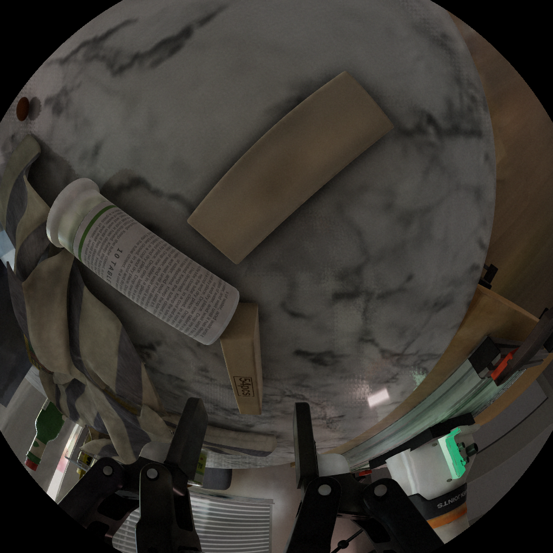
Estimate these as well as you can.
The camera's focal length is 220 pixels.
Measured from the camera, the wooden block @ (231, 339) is 8.4 cm away.
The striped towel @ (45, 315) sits 7.0 cm from the camera.
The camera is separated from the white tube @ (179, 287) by 7.2 cm.
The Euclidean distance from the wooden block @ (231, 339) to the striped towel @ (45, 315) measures 11.1 cm.
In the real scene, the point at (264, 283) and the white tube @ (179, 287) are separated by 4.1 cm, point to point.
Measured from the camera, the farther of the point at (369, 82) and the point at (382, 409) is the point at (382, 409).
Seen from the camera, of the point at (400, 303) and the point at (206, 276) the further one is the point at (400, 303).
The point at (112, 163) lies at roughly 7.0 cm from the camera.
